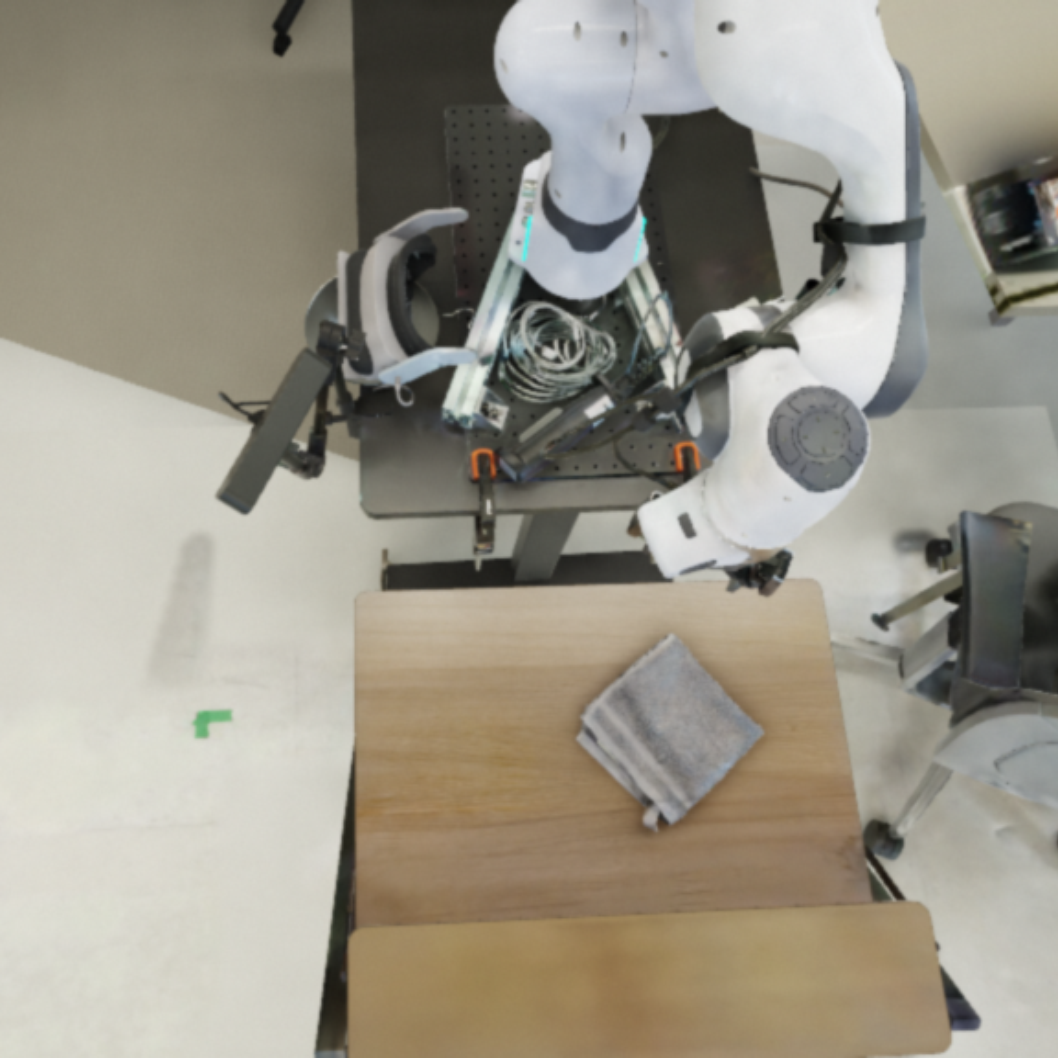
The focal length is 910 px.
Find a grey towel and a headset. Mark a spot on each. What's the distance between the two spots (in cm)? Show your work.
Grey towel: pixel (662, 752), depth ≈ 113.8 cm
Headset: pixel (393, 357), depth ≈ 110.6 cm
Gap across the image ≈ 59.0 cm
Depth gap = 113.8 − 110.6 = 3.2 cm
Straight-line distance = √(gap across the image² + depth gap²) = √(59.0² + 3.2²) = 59.1 cm
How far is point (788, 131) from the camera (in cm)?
59.1
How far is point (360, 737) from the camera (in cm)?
115.0
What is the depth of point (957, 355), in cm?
216.6
